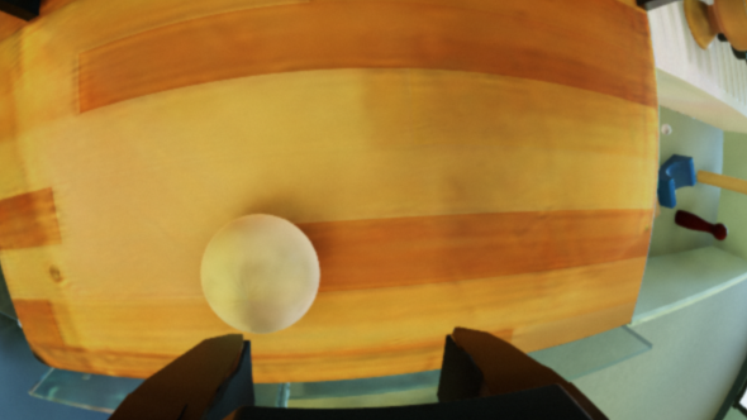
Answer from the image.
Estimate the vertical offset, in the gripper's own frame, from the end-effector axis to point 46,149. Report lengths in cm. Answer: 6.9 cm up
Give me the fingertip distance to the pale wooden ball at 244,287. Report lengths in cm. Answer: Around 3.6 cm
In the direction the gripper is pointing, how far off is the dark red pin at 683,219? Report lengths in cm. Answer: Around 13.8 cm
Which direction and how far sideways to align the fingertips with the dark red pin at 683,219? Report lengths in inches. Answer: 15.0 in right
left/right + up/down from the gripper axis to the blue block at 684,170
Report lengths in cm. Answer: 35.5 cm right, 8.0 cm up
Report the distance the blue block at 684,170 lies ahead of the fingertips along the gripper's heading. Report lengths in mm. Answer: Around 128 mm
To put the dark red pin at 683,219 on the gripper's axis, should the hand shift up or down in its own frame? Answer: Up
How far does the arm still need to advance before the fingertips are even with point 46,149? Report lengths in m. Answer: Around 0.047 m
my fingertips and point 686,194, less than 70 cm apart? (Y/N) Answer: Y
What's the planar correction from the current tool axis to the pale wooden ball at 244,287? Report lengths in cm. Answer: 3.0 cm left, 1.7 cm up
